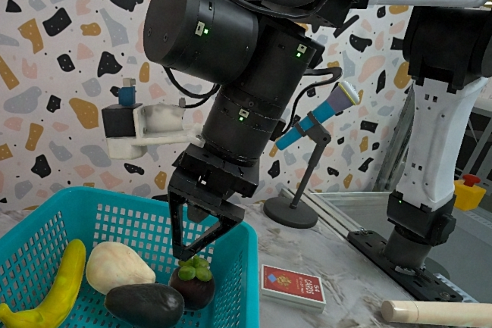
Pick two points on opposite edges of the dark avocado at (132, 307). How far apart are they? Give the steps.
True size ≈ 9.0 cm
Edge pixels: (105, 307), (184, 307)
Apparent size = 184 - 105 = 79 px
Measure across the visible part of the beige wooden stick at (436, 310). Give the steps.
True size ≈ 3.2 cm
Edge pixels: (436, 324), (437, 301)
Apparent size = sqrt((437 - 436)^2 + (324 - 301)^2) = 23 px
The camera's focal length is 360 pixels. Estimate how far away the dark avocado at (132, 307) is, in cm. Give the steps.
Distance = focal length * true size / apparent size = 360 * 9.0 / 79 = 41.0 cm
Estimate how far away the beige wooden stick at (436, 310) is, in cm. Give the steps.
Distance = focal length * true size / apparent size = 360 * 3.2 / 23 = 50.1 cm
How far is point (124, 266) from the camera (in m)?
0.44
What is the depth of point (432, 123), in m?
0.45
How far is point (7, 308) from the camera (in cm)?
33.3
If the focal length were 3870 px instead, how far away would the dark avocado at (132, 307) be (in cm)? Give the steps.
Distance = focal length * true size / apparent size = 3870 * 9.0 / 79 = 440.9 cm
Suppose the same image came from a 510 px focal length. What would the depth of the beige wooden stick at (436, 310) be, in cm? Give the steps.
Distance = focal length * true size / apparent size = 510 * 3.2 / 23 = 71.0 cm
